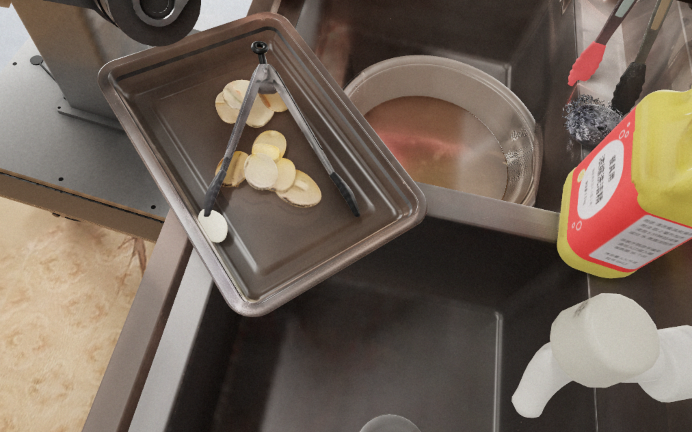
Verify: the yellow jug @ <627, 197> has smaller depth from the camera than the potato slice @ <265, 166>. yes
Verify: the white tap @ <621, 341> has smaller depth from the camera than the black tipped utensil @ <625, 86>. yes
Verify: pixel <23, 99> has smaller depth from the camera than pixel <467, 294>. no
Verify: pixel <61, 232> has smaller depth from the camera than pixel <102, 82>. no
Verify: the steel wool @ <585, 125> has smaller depth from the camera than pixel <104, 345>. yes
Verify: pixel <391, 178> has smaller depth from the camera than pixel <243, 2>. yes
